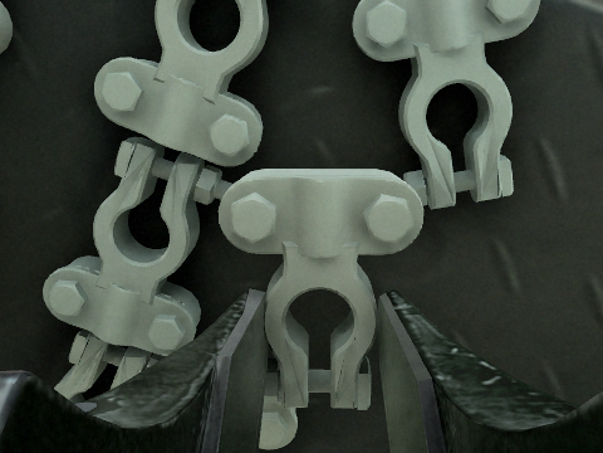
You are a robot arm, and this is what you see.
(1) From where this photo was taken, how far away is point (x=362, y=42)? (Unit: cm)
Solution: 15.3
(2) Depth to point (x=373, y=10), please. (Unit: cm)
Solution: 14.7
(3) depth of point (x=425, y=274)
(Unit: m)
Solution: 0.184
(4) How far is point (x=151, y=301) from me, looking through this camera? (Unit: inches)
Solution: 6.9
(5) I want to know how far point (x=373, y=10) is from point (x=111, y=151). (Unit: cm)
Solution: 8.9
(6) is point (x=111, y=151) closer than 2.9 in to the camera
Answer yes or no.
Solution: No.
